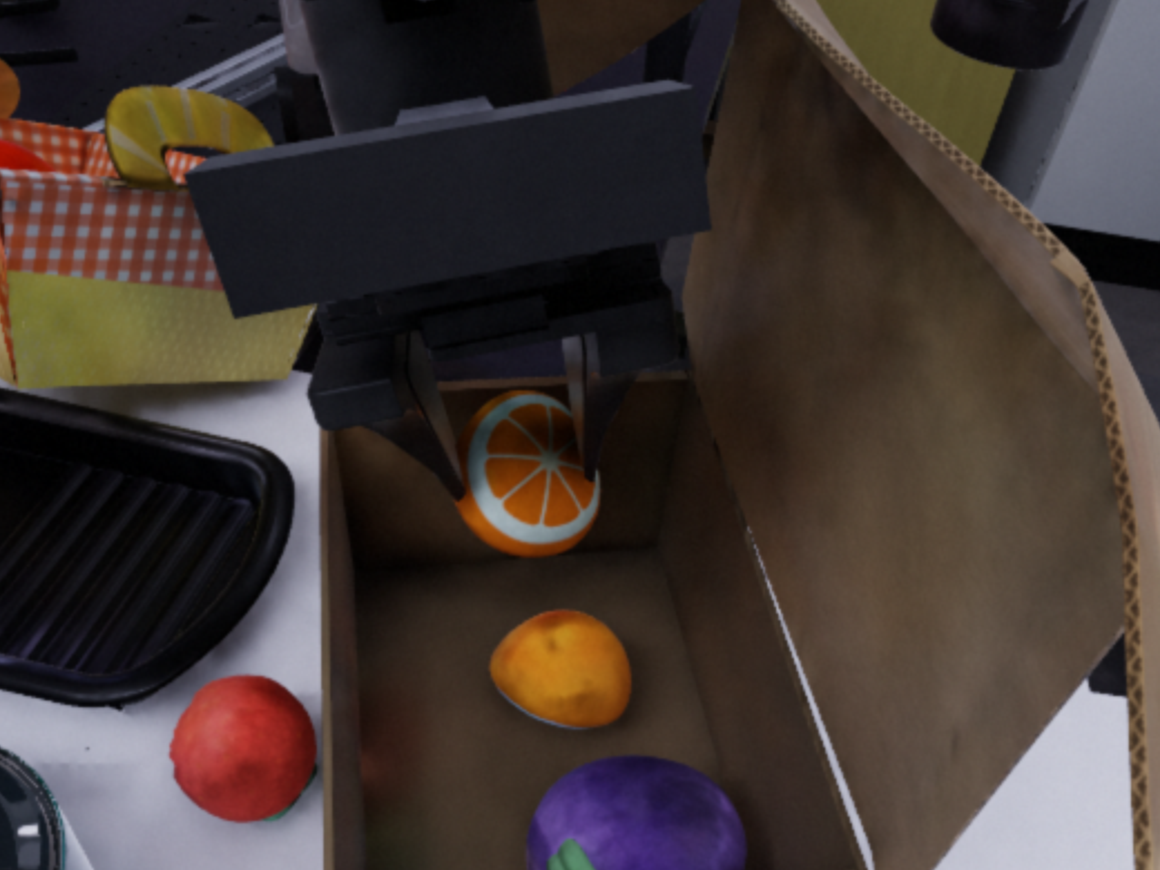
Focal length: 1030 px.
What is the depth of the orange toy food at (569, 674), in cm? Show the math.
Actual size ≈ 5.6 cm
Edges: (520, 625), (615, 720)
Size in pixels = √((615 − 520)² + (720 − 625)²) = 134 px
Distance = focal length × actual size / size in pixels = 1030 × 5.6 / 134 = 43.0 cm
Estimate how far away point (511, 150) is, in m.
0.18
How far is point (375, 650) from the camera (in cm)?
45.5
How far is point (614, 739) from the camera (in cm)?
44.0
